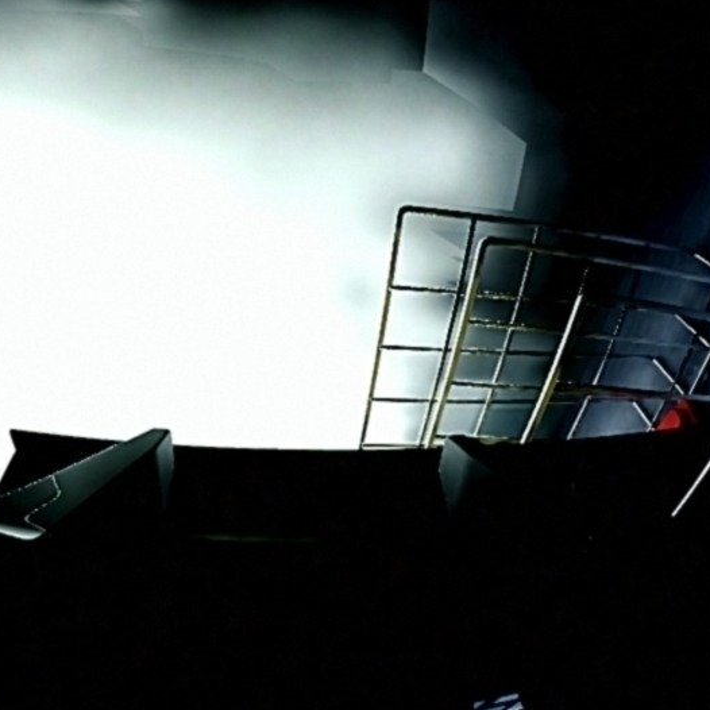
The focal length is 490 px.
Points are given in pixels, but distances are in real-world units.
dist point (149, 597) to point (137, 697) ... 11 centimetres
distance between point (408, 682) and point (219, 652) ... 8 centimetres
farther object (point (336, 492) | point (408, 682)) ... point (408, 682)
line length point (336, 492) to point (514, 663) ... 6 centimetres
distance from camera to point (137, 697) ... 16 centimetres
